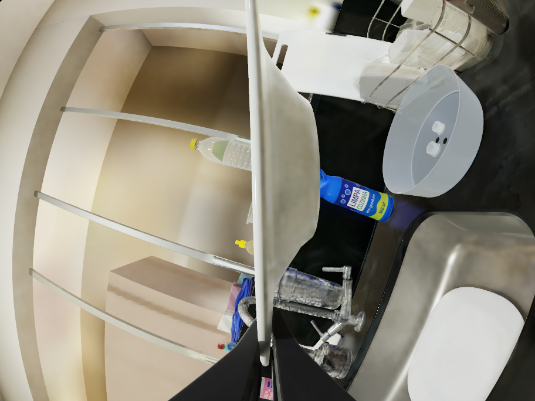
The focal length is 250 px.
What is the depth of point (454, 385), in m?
0.327
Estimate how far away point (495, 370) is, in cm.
25.1
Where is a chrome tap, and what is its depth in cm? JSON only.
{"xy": [317, 294], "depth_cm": 48.9}
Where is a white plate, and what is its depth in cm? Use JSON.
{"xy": [274, 163], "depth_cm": 9.5}
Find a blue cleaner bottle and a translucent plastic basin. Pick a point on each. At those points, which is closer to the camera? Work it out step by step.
Blue cleaner bottle: pixel (338, 196), depth ≈ 53.7 cm
Translucent plastic basin: pixel (432, 161), depth ≈ 40.6 cm
Depths: 40.6 < 53.7
Answer: translucent plastic basin
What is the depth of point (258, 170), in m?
0.062
